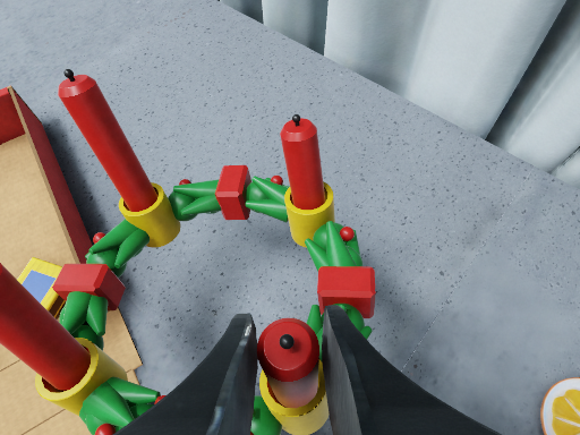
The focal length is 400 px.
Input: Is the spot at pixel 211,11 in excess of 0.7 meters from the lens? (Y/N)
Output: N
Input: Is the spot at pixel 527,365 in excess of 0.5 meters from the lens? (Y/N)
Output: N
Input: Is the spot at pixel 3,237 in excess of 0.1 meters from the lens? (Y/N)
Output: Y
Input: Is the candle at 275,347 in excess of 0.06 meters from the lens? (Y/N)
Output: Y
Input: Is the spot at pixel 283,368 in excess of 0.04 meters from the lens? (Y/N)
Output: Y
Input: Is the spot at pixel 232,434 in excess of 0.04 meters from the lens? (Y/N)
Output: Y
